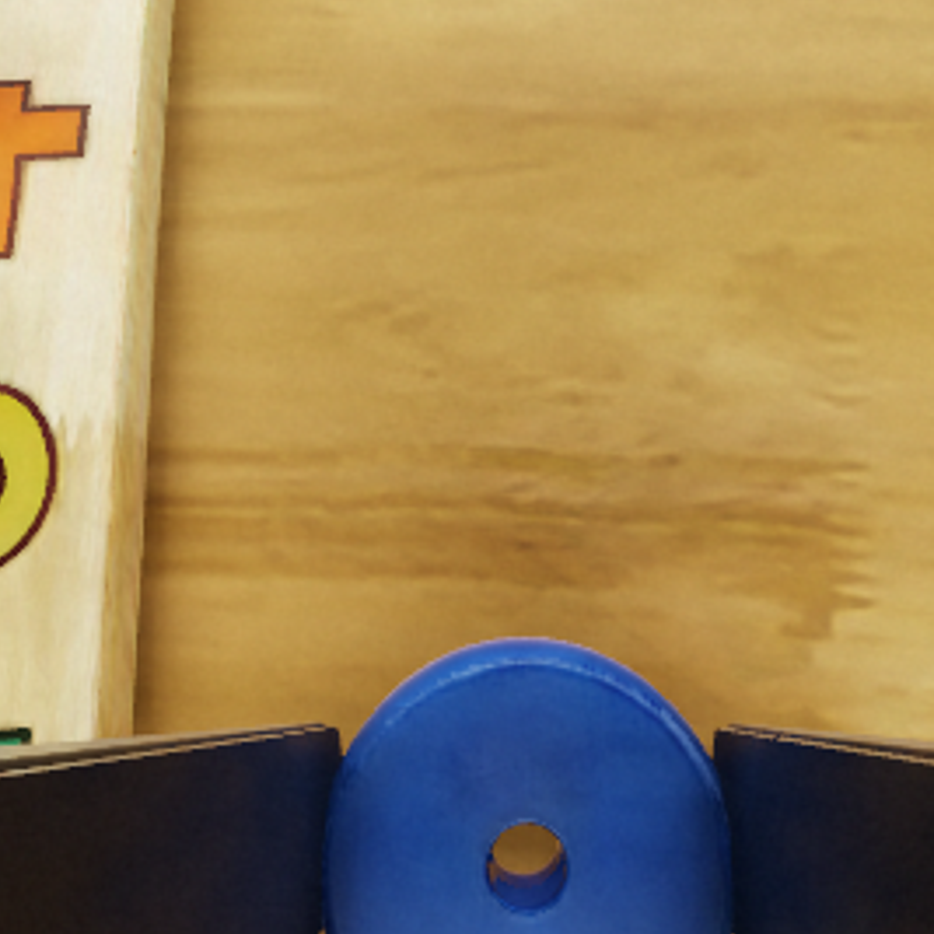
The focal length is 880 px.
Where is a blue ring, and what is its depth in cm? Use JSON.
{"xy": [491, 715], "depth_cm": 8.1}
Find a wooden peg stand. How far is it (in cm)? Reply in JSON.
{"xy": [22, 204], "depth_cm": 12.4}
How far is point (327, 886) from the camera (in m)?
0.077
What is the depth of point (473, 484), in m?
0.125
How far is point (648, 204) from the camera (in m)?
0.136
